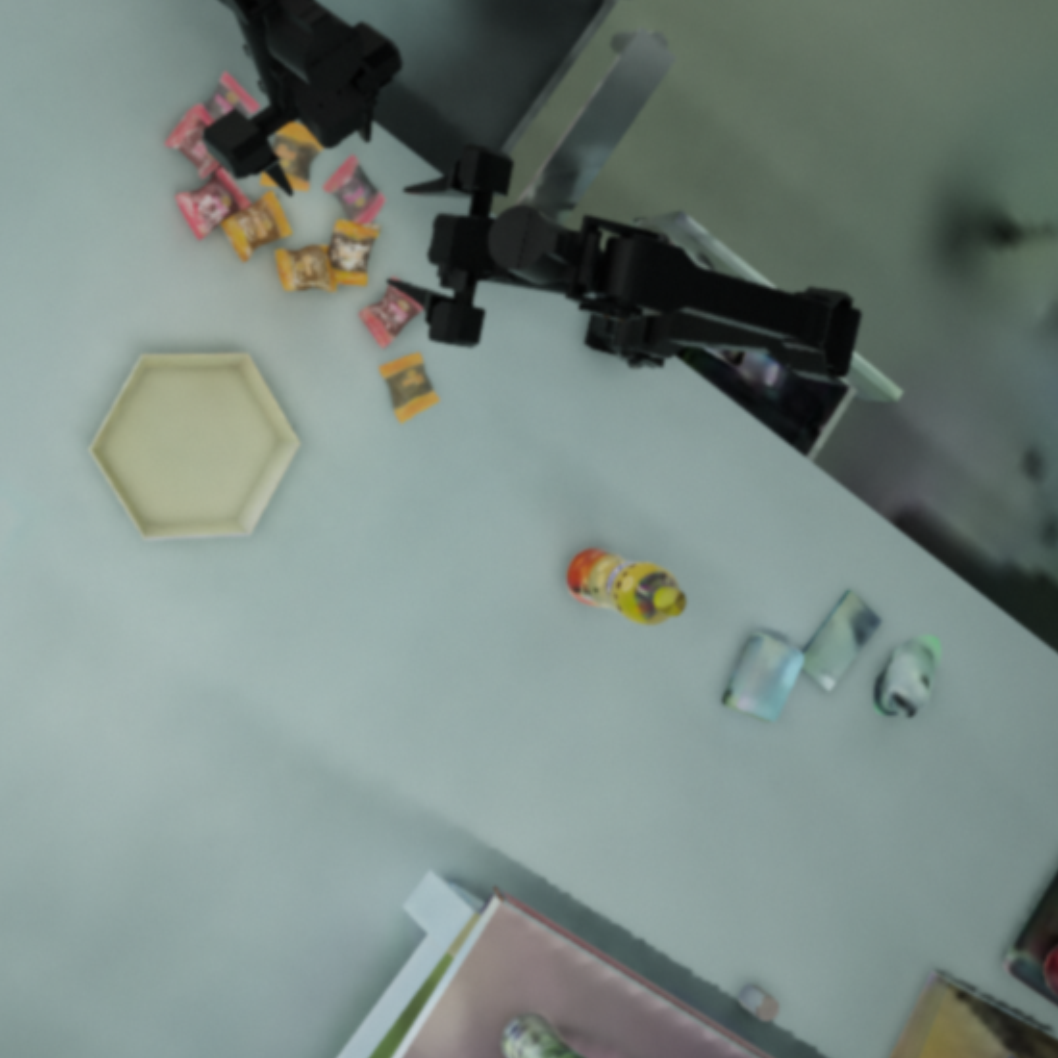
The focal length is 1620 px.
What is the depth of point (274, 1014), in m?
1.88
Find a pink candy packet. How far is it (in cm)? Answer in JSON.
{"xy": [208, 204], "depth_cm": 174.5}
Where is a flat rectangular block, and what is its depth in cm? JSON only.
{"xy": [818, 653], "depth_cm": 204.4}
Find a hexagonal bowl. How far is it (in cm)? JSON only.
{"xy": [181, 479], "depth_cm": 178.6}
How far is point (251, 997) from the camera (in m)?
1.87
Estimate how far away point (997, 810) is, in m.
2.16
